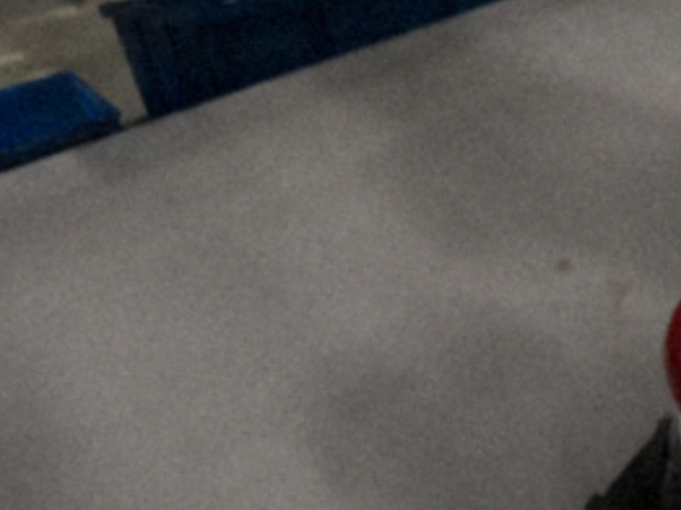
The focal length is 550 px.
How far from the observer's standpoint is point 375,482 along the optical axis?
13.9 centimetres

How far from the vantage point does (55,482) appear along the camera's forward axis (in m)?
0.15

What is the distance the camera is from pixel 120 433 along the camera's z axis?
0.16 meters

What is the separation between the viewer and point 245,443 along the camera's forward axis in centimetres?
15.0

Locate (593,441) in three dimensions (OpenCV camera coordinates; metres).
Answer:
(0.069, 0.048, 0.139)

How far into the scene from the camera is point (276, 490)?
14.1cm

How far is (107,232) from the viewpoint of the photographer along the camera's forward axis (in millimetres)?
213

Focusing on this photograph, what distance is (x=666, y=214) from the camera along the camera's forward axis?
0.639 ft

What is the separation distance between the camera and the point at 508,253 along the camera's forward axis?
0.19 metres

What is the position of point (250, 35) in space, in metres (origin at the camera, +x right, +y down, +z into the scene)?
(-0.084, -0.238, 0.583)

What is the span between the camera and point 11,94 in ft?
3.65

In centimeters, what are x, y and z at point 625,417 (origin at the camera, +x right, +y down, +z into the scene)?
(8.0, 4.3, 14.3)

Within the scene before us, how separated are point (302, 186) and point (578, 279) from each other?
11.2cm
